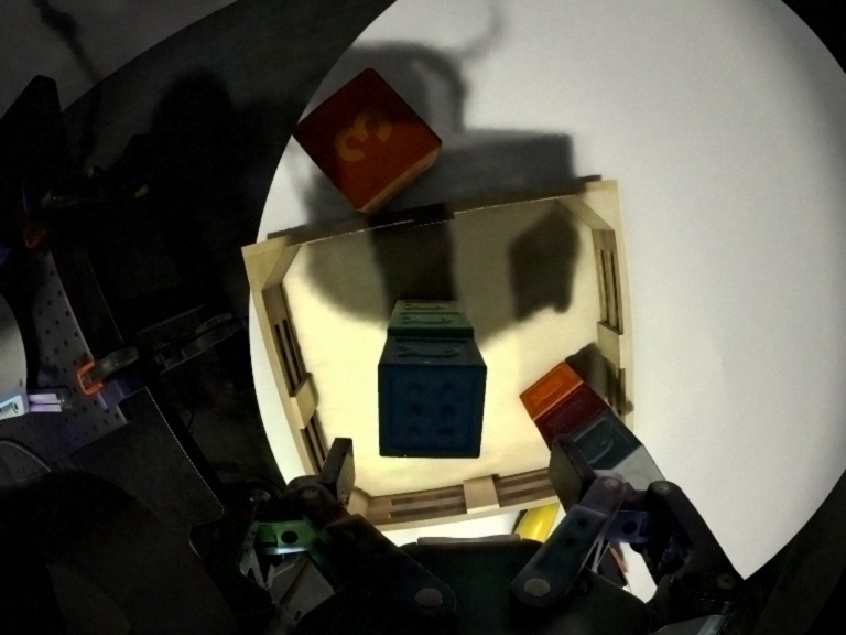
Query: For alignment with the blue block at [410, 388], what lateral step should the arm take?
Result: 2.0 centimetres left.
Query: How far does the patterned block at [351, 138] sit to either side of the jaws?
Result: 6.0 centimetres left.
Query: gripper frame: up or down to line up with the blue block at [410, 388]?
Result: Up.
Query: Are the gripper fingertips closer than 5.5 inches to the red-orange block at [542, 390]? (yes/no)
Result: No.
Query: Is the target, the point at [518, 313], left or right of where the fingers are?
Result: Right.
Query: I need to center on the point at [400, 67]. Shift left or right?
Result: Left.
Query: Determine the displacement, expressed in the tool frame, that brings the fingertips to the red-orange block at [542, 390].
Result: 9.2 centimetres right, 4.3 centimetres down, 16.2 centimetres forward.
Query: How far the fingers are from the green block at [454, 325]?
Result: Approx. 9.7 centimetres.
